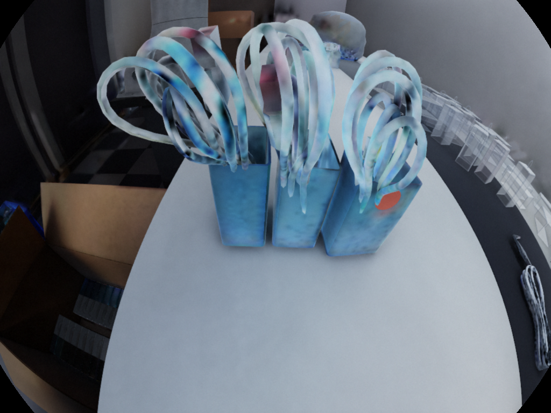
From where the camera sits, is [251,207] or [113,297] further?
[113,297]

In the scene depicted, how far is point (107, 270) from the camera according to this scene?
1.484ft

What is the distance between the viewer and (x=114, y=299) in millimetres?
529

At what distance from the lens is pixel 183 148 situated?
65 millimetres

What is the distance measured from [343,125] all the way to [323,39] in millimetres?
1228

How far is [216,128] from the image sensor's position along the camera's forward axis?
0.09 metres

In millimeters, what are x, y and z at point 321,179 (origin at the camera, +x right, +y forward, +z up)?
(22, 105, 13)

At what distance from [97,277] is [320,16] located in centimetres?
154.0

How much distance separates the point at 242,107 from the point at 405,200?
10.0 cm

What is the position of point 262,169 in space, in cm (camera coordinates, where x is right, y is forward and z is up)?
(-0.6, 10.0, 1.7)

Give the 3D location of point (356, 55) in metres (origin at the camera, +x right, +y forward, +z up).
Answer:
(0.448, 0.953, 0.835)

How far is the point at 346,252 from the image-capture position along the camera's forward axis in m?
0.14

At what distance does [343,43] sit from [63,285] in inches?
63.07

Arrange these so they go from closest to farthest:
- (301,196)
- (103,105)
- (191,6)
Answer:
(103,105) < (301,196) < (191,6)

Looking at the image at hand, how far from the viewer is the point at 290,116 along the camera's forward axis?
0.184 ft

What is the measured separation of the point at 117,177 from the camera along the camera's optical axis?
3.798 feet

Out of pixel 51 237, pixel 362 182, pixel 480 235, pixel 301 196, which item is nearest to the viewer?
pixel 362 182

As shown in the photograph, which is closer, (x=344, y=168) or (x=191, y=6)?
(x=344, y=168)

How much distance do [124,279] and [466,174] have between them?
81.1 cm

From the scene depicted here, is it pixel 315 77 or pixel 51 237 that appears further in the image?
pixel 51 237

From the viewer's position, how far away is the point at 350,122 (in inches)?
2.49

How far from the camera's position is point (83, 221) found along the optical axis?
379 millimetres

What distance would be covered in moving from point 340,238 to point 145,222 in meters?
0.40
